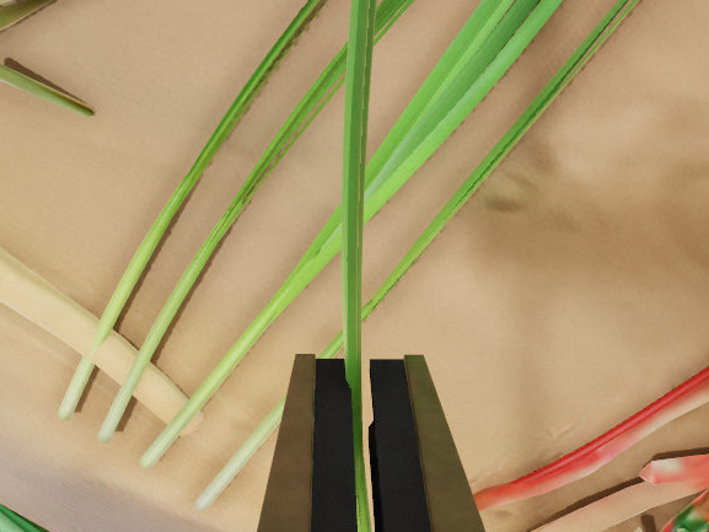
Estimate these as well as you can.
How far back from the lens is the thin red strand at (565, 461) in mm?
339
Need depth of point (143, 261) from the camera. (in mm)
309
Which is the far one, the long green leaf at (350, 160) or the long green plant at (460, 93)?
long green plant
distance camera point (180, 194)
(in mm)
299
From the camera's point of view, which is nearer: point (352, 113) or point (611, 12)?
point (352, 113)
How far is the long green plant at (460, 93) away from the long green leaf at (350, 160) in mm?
127
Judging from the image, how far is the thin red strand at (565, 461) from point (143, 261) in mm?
166
